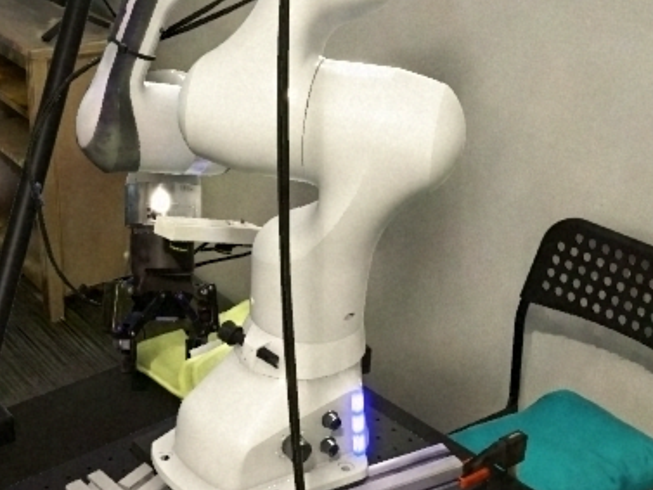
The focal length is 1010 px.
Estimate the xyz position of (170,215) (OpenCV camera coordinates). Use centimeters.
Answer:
(-17.6, -3.3, 114.5)

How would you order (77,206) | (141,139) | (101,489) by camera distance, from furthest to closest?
(77,206) > (141,139) > (101,489)

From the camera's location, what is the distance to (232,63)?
0.86 m

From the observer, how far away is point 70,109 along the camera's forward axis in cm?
252.0

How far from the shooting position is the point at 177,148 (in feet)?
3.49

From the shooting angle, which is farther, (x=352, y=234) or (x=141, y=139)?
(x=141, y=139)

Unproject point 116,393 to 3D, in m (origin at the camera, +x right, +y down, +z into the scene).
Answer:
(-0.248, 0.176, 1.196)

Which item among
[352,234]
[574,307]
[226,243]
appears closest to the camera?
[352,234]

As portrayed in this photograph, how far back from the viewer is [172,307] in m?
1.18

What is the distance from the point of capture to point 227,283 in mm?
2661

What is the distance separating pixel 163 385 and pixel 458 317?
0.94m

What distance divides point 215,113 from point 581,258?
92.2 cm

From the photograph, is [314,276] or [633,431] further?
[633,431]

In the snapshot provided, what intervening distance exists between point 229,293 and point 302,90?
1.85m

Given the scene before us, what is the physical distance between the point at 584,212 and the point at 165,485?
38.68 inches

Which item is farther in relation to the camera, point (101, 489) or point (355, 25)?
point (355, 25)

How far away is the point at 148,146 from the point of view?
1.05 m

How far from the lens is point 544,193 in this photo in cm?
176.0

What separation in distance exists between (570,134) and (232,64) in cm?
96.0

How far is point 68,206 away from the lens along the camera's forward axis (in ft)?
8.61

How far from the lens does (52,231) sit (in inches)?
102.75

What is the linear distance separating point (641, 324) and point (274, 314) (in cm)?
82.2

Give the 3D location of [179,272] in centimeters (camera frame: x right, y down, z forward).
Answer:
(-16.8, 3.2, 115.6)
